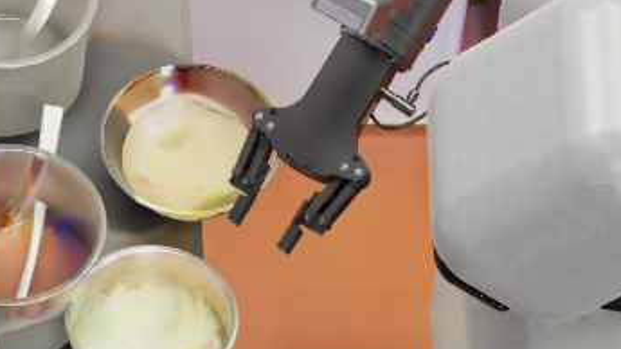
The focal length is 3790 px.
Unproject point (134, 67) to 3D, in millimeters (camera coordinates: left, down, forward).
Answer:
(131, -80, 2825)

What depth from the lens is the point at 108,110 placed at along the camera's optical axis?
2739mm

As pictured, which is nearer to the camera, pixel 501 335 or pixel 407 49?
pixel 501 335

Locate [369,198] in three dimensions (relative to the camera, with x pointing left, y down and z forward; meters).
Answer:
(-0.059, 0.024, 3.759)

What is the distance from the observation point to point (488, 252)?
79.68 inches

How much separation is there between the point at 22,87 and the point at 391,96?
0.287 meters

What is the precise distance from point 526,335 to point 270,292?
154.8 centimetres

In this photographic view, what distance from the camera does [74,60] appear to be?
2.748 metres

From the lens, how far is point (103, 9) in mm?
2855

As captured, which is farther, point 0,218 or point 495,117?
point 0,218

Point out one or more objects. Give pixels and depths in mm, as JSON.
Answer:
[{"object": "long spoon", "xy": [38, 229], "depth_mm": 2676}]

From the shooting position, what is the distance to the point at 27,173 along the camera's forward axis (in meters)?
2.663

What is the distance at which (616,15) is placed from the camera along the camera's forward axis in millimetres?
2024

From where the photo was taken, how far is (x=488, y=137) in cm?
203.3

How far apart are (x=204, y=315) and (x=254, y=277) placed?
3.397 feet

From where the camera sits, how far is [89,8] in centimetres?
272.7

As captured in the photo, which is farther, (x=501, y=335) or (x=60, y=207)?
(x=60, y=207)

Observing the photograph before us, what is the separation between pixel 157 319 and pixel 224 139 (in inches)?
6.50
